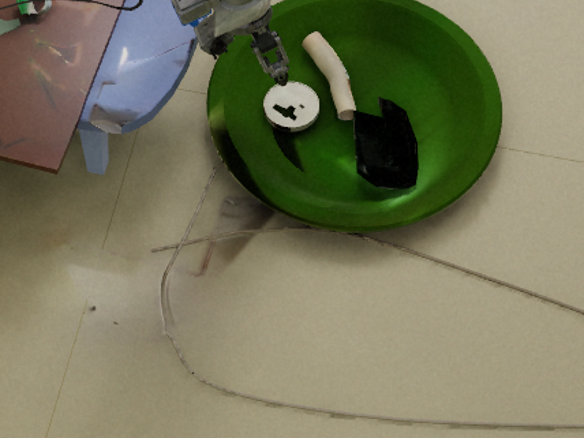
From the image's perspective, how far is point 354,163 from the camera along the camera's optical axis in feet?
8.685

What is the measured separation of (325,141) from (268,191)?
5.73 inches

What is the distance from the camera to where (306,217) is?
255.1 cm

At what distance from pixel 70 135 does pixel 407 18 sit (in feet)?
1.909

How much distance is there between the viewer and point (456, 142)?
265.5 cm

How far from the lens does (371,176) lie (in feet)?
8.533

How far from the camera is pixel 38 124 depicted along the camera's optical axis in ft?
8.047

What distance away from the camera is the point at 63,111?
97.05 inches

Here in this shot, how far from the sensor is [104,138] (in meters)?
2.565

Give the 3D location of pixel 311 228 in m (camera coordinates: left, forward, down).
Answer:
(-0.027, 2.587, 0.013)

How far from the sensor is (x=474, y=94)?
105.31 inches

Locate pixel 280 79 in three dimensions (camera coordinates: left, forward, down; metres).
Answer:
(0.015, 2.528, -0.191)
